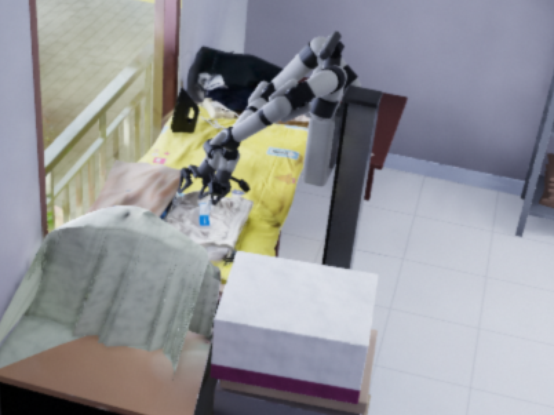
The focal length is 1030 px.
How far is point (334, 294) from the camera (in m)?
3.190
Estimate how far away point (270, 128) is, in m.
4.426
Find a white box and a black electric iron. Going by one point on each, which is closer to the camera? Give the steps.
White box: at (276, 338), depth ~ 304.8 cm
Black electric iron: at (178, 126), depth ~ 431.0 cm
Compare the depths: 304.8 < 431.0
Answer: white box
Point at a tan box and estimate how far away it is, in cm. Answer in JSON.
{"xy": [360, 410], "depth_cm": 316.0}
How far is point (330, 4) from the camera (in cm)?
524.2
